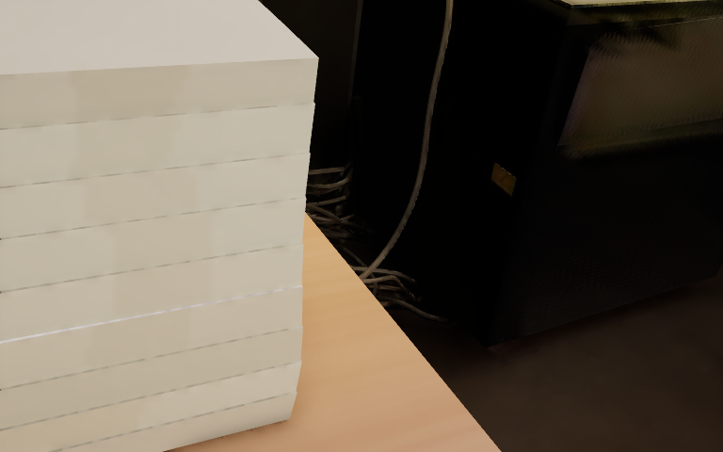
- distance camera to the point at (653, 348): 1.65 m.
- the point at (41, 195) to the point at (138, 361) straight line: 0.06 m.
- Distance (the point at (653, 348), the point at (294, 366)): 1.53 m.
- sensor-to-point at (457, 353) distance: 1.57 m.
- far object the point at (138, 361) vs the point at (326, 132): The point at (326, 132).
